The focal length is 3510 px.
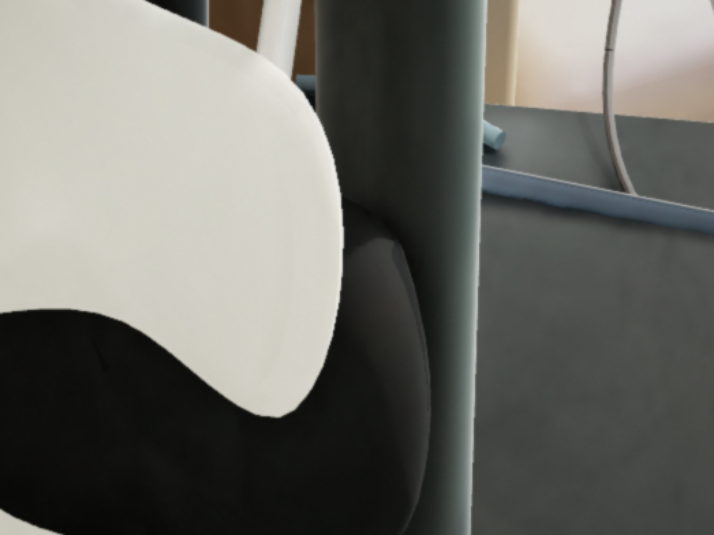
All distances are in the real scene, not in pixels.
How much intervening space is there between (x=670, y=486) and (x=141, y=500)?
0.625 meters

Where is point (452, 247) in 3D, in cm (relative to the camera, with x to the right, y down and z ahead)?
(1.6, -0.3, 59.8)

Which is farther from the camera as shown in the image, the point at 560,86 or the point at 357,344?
the point at 560,86

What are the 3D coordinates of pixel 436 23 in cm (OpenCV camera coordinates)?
(1.3, -3.9, 56.2)

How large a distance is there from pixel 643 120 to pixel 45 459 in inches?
30.02

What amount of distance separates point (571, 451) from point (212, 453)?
2.097 ft

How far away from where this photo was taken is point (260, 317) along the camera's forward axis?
0.563 meters

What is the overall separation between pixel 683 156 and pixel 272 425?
0.768 meters

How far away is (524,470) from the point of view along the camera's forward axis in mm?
1229

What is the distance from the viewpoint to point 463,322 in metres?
0.614

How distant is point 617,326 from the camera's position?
1.283 metres

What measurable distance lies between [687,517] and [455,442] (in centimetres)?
59.2

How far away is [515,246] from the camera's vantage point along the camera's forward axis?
1.314 m

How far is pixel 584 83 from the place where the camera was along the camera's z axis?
5.973 feet

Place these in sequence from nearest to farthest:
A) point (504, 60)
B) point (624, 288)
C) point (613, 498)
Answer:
point (613, 498) → point (624, 288) → point (504, 60)

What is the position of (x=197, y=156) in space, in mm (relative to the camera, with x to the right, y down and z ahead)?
(-25, -18, 555)

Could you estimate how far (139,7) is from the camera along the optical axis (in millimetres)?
557

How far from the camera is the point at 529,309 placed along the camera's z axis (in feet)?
4.230

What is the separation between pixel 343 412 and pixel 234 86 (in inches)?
2.83

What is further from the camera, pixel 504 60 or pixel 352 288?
pixel 504 60

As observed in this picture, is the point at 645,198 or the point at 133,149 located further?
the point at 645,198

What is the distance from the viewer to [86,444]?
0.620 metres

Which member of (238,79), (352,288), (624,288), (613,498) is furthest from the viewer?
(624,288)
